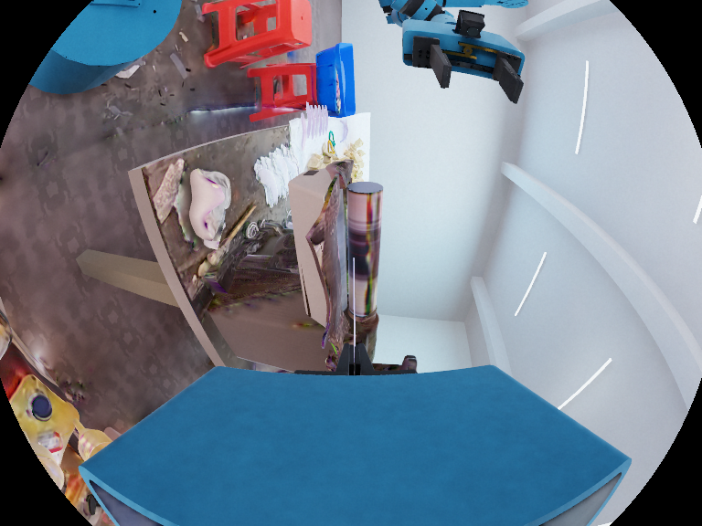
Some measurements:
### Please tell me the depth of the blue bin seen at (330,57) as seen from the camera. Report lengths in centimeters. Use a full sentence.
The range from the camera to the blue bin seen at (330,57) is 109.8 centimeters.

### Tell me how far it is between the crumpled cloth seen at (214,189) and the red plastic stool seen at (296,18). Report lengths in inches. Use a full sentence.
The actual distance between the crumpled cloth seen at (214,189) and the red plastic stool seen at (296,18) is close to 46.6 inches.

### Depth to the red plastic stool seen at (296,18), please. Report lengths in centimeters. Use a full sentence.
In this image, the depth of the red plastic stool seen at (296,18) is roughly 79.0 centimeters.

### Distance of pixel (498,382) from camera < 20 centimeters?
yes

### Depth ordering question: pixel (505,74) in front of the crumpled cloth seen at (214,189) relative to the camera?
yes

